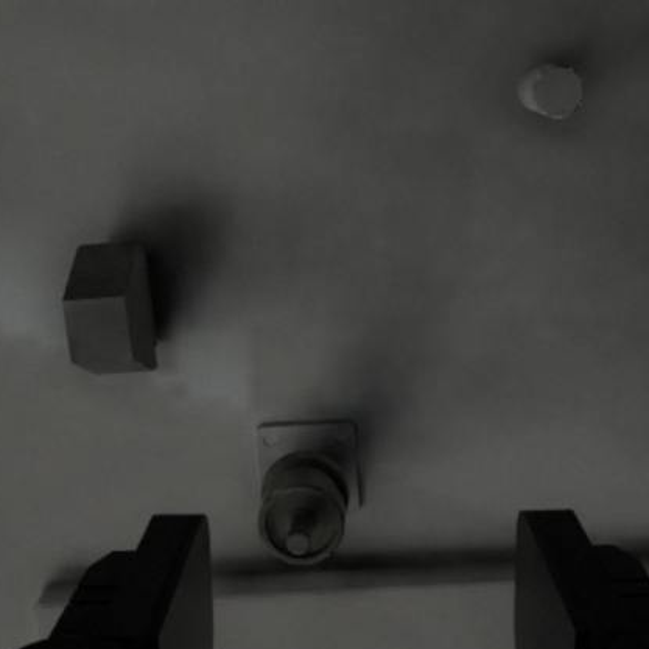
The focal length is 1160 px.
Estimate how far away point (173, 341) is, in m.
0.200
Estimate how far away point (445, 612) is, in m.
0.205
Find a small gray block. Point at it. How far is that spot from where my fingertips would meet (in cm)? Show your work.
Where the fingertips would meet: pixel (364, 594), depth ≈ 15.2 cm
Small gray block: pixel (106, 296), depth ≈ 17.2 cm
Ahead = object depth − fingertip depth = 17.2 − 15.2 = 2.0 cm
Right of the fingertips ≈ -3.8 cm
Down from the fingertips ≈ -4.0 cm
Distance = √(ahead² + right² + down²) = √(2.0² + (-3.8)² + (-4.0)²) = 5.9 cm
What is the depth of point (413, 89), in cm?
18.9
